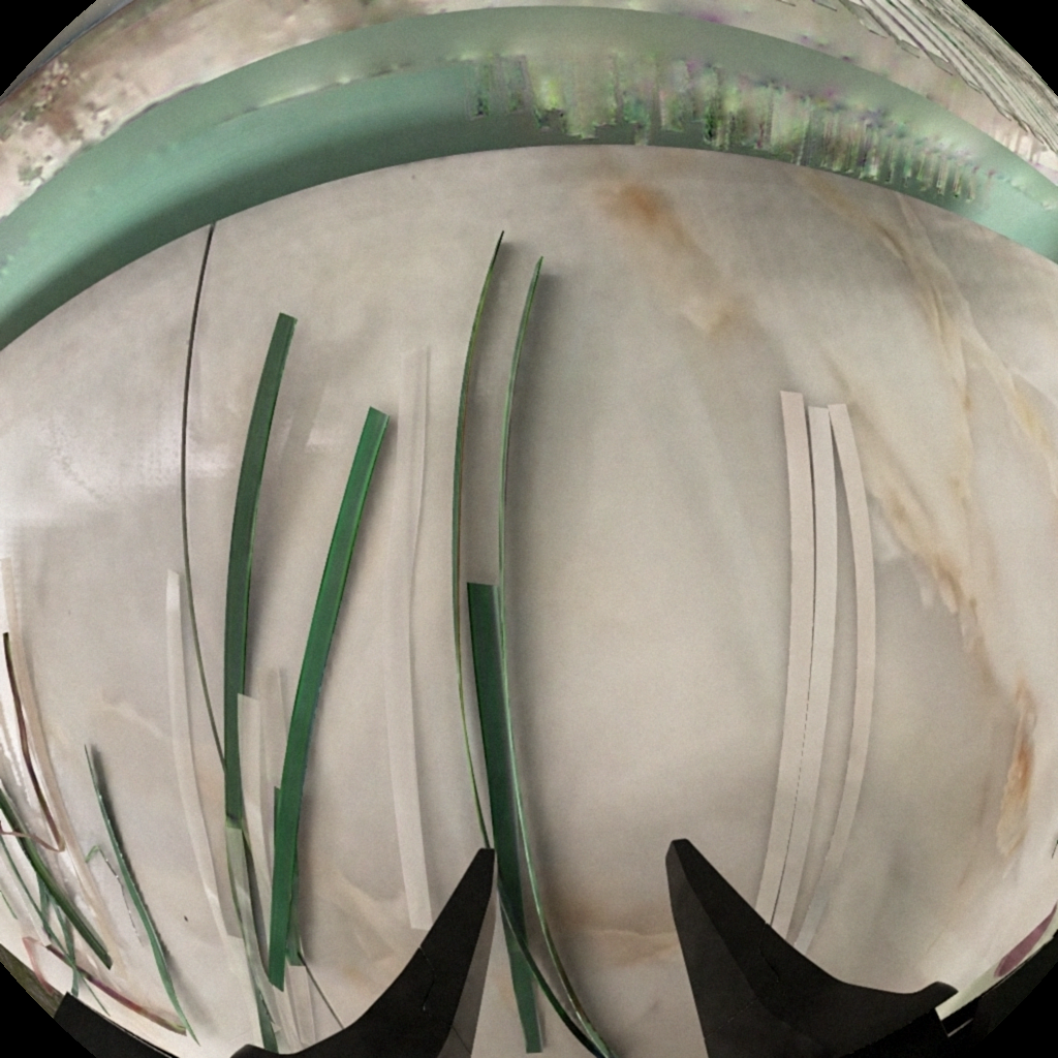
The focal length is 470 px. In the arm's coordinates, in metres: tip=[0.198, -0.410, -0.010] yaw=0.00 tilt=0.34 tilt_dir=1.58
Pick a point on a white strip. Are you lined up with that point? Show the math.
White strip: pixel (803, 572)
Where the gripper would land: (570, 782)
Gap right in the image ≈ 0.081 m
Gap up in the image ≈ 0.070 m
Image right, in the arm's axes = (cos(yaw), sin(yaw)) = (cos(0.00), sin(0.00)) = (1.000, 0.000)
Image up, in the arm's axes = (-sin(yaw), cos(yaw)) = (0.000, 1.000)
Move = gap right * image right + gap up * image up = 0.081 * (1.000, 0.000) + 0.070 * (0.000, 1.000) = (0.081, 0.070) m
Goal = tip + move = (0.198, -0.410) + (0.081, 0.070) = (0.279, -0.340) m
Length of the move = sqrt(0.081^2 + 0.070^2) = 0.107 m
Lined up (within 0.02 m)? 0.107 >= 0.02, so no
